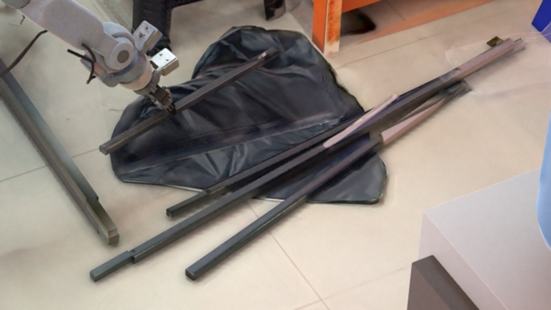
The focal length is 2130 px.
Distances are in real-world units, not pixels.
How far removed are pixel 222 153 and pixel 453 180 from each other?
486mm

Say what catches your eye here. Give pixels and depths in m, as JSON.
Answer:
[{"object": "black metal bar", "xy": [117, 143], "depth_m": 4.263}]

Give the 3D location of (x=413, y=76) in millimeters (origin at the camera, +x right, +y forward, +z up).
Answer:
(303, 4675, 172)

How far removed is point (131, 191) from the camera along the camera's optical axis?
437.4 cm

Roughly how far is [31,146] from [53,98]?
0.517 feet

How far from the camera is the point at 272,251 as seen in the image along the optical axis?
425.9cm

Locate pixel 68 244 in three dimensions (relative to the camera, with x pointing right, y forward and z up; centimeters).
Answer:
(-41.3, 425.4, -17.9)

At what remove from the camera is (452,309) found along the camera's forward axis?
2.770 meters

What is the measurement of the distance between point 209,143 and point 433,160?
0.474 meters

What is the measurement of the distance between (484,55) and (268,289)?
0.833 metres

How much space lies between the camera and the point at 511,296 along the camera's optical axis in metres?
2.720

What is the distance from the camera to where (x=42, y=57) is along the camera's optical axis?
15.365ft

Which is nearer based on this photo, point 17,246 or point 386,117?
point 17,246

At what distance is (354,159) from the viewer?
4440 millimetres

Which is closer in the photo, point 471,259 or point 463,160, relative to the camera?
point 471,259

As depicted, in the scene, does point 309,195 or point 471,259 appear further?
point 309,195

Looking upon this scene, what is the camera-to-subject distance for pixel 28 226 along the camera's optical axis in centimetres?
428.9

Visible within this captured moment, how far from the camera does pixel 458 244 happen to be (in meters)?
2.787
